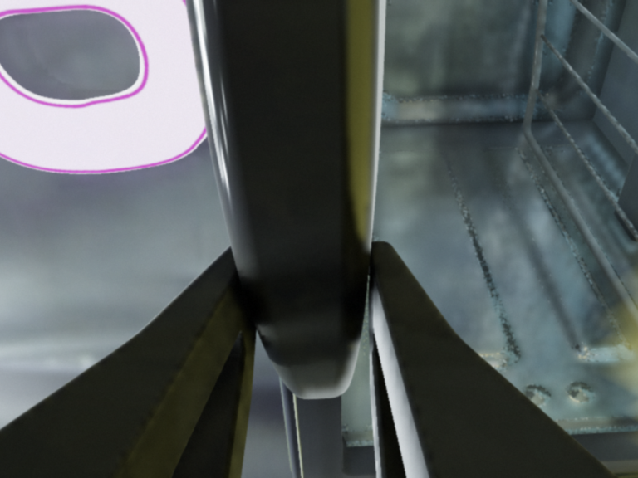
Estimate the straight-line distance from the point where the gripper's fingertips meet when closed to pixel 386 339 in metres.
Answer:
0.034

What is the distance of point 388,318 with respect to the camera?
7.0 cm

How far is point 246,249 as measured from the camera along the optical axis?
7.5 centimetres

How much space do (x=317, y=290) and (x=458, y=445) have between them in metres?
0.036

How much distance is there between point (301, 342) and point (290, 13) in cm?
5.2

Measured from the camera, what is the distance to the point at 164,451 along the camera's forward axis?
0.057 meters

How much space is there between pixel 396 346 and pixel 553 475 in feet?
0.074

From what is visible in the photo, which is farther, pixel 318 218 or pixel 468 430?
pixel 318 218

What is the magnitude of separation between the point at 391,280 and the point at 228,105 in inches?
1.32

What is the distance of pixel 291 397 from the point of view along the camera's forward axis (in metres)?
0.154

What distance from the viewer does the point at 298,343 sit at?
0.305ft

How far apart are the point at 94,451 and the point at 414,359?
0.031 meters

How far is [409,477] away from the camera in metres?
0.056

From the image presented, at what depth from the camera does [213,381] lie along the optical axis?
7.4cm

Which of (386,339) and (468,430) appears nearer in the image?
(468,430)

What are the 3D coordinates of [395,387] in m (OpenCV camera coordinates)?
(0.008, 0.016, 0.064)

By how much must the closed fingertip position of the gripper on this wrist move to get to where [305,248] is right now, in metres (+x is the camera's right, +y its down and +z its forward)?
(-0.001, -0.004, -0.028)

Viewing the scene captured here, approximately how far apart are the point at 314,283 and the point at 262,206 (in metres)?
0.015

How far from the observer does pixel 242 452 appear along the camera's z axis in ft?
0.305

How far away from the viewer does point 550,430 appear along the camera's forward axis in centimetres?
5.0

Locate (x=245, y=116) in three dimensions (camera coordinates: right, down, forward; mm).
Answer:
(-7, -12, 62)

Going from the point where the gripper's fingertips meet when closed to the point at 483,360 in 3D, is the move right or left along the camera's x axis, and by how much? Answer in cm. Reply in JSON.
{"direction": "right", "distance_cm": 1.8}

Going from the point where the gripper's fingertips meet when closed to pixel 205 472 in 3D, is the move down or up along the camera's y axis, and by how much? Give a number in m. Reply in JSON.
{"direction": "down", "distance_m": 0.027}

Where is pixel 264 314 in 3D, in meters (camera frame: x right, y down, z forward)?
(-0.008, 0.011, 0.086)
